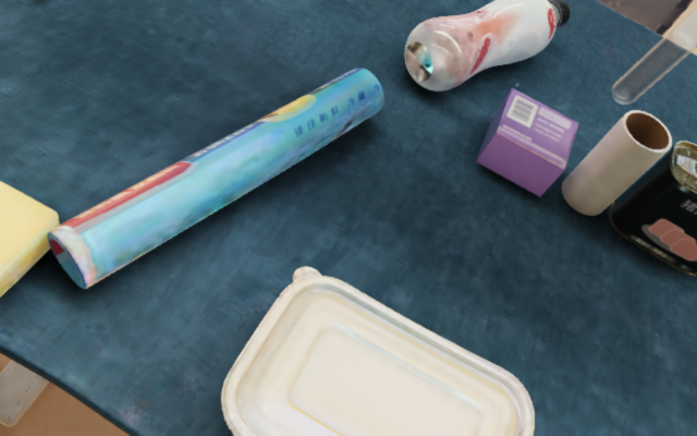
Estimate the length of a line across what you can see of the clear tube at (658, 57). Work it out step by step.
True span ≈ 2.0 cm
Edge pixels: (651, 49), (670, 69)
Span in pixels = √((670 - 651)² + (69 - 49)²) = 28 px
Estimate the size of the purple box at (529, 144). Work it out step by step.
True span ≈ 8.3 cm
Edge pixels: (490, 123), (566, 163)
Span in pixels = √((566 - 490)² + (163 - 123)²) = 86 px
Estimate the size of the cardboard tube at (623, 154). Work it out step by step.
True span ≈ 10.6 cm
Edge pixels: (571, 207), (658, 120)
Span in pixels = √((658 - 571)² + (207 - 120)²) = 123 px
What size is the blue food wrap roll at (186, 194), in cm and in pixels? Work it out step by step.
True span ≈ 29.3 cm
Edge pixels: (60, 263), (382, 88)
Span in pixels = √((382 - 60)² + (263 - 88)²) = 366 px
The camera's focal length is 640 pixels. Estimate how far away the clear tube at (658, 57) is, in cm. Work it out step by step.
Distance from the camera = focal length · true span / span in pixels = 640 · 2.0 / 28 = 45.7 cm
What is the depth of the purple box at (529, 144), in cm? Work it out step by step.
Distance from the camera = focal length · true span / span in pixels = 640 · 8.3 / 86 = 61.8 cm
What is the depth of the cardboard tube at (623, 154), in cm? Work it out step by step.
Distance from the camera = focal length · true span / span in pixels = 640 · 10.6 / 123 = 55.2 cm
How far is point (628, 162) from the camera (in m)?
0.542
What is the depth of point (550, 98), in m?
0.683
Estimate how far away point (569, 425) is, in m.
0.483
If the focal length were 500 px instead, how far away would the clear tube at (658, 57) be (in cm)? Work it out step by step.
Distance from the camera = focal length · true span / span in pixels = 500 · 2.0 / 28 = 35.7 cm
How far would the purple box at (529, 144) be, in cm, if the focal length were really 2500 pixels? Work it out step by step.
Distance from the camera = focal length · true span / span in pixels = 2500 · 8.3 / 86 = 241.3 cm
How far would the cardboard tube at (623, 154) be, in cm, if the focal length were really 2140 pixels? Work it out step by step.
Distance from the camera = focal length · true span / span in pixels = 2140 · 10.6 / 123 = 184.4 cm
